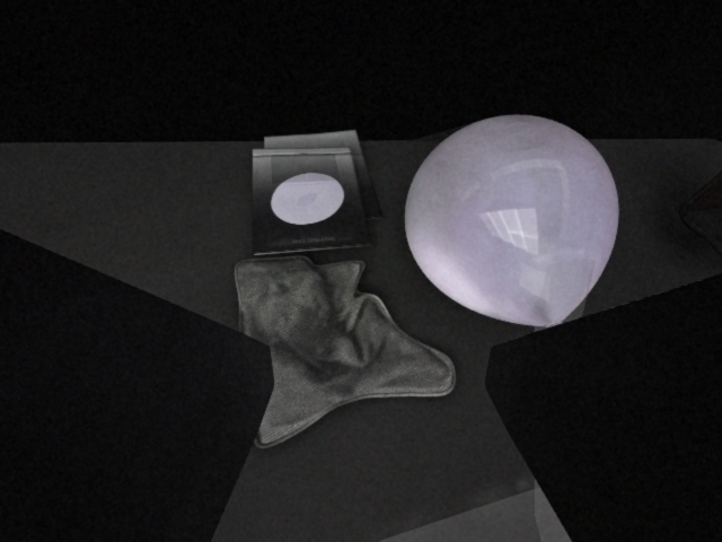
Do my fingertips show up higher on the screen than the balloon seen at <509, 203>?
No.
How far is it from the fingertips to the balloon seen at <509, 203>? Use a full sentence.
The balloon seen at <509, 203> is located 18.2 cm from the end effector's fingertips.
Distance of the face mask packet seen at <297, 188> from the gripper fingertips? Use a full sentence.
The gap between the jaw tips and the face mask packet seen at <297, 188> is about 33.6 cm.
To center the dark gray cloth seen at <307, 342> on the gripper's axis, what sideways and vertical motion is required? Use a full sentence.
To center the dark gray cloth seen at <307, 342> on the tool axis, the gripper moves 5.2 cm left and 11.5 cm down.
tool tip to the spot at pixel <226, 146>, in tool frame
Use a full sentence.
From the current fingertip position, the spot at pixel <226, 146> is reached by moving 18.6 cm left, 4.8 cm up and 39.8 cm forward.
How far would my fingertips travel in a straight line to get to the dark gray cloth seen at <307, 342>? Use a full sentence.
The separation between the fingertips and the dark gray cloth seen at <307, 342> measures 21.8 cm.
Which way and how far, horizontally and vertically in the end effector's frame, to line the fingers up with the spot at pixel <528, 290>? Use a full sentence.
The sideways and vertical offset from the gripper's axis to the spot at pixel <528, 290> is 11.4 cm right and 4.7 cm down.
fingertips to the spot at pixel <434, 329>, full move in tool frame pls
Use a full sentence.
The TCP reaches the spot at pixel <434, 329> after a tool-frame translation of 6.9 cm right, 12.1 cm down and 21.0 cm forward.
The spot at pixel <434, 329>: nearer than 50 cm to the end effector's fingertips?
Yes
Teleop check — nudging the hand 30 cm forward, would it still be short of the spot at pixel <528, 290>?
No
